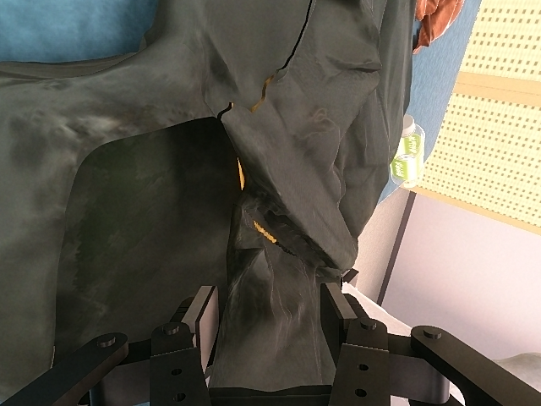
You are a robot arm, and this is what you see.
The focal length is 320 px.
> nearer the camera? the clear plastic bottle at (408,153) or the surface at (175,363)
The surface at (175,363).
> nearer the camera? the surface at (90,127) or the surface at (152,165)
The surface at (90,127).
> nearer the camera? the surface at (237,41) or the surface at (303,371)
The surface at (237,41).
> nearer the camera? the surface at (288,290) or the surface at (211,262)
The surface at (288,290).
> How far would I have to move to get from the surface at (152,165) to the clear plastic bottle at (408,153) in a straight line?
0.419 metres.
> If you stretched a string from the surface at (211,262) straight to the surface at (288,290), how long would it be?
0.091 metres.
> how far between the surface at (90,127) and the surface at (237,41)
0.087 metres.
